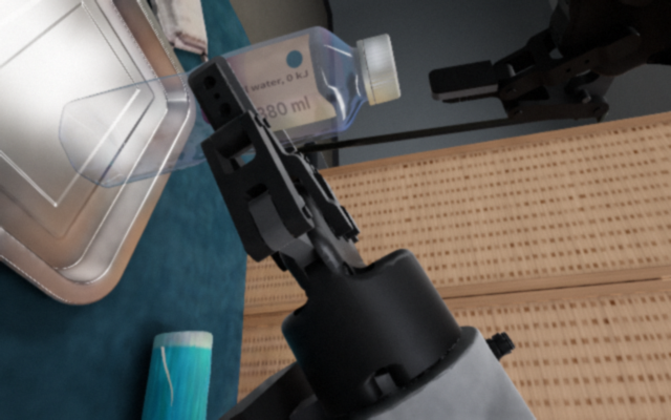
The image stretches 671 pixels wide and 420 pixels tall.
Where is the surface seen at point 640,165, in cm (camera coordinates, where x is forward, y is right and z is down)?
(108.6, 81.6, -11.9)

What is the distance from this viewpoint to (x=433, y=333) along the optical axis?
0.549 ft

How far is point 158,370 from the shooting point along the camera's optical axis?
31.1 cm

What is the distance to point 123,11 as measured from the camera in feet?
1.149

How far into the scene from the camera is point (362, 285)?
0.166m

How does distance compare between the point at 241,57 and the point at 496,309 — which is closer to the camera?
the point at 241,57

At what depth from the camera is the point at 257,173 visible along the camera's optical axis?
5.97 inches

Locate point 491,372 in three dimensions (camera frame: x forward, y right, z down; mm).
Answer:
(166, 64, 66)

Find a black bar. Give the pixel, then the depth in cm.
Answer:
(423, 132), 101.5 cm

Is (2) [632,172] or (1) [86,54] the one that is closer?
(1) [86,54]

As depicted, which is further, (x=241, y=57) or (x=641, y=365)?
(x=641, y=365)

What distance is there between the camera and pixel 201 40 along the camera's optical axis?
0.461m

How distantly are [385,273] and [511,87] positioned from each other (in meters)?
0.143

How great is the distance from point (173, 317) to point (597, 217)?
3.467 ft

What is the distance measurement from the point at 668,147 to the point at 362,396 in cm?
131.2

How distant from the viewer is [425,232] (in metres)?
1.132

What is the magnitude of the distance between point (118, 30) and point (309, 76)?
0.252 m

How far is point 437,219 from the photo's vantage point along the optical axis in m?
1.144
